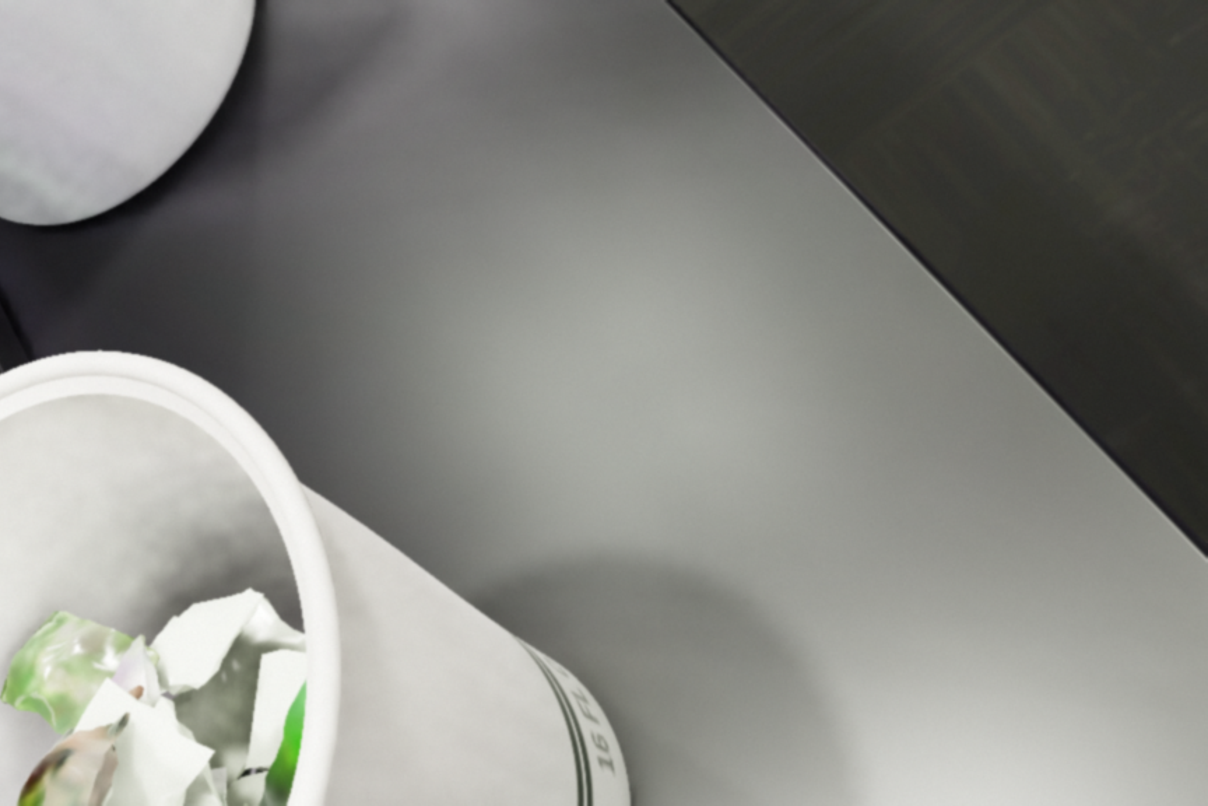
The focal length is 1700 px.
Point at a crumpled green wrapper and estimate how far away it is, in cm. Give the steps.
Pixel: (55, 693)
Opposite edges: (37, 712), (90, 620)
Span in pixels = √((90 − 37)² + (712 − 620)²) = 106 px
Physical span ≈ 1.5 cm
Distance from the camera = focal length × physical span / span in pixels = 1700 × 1.5 / 106 = 24.1 cm
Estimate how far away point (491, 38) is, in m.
0.344
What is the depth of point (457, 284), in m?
0.328
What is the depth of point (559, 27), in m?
0.336
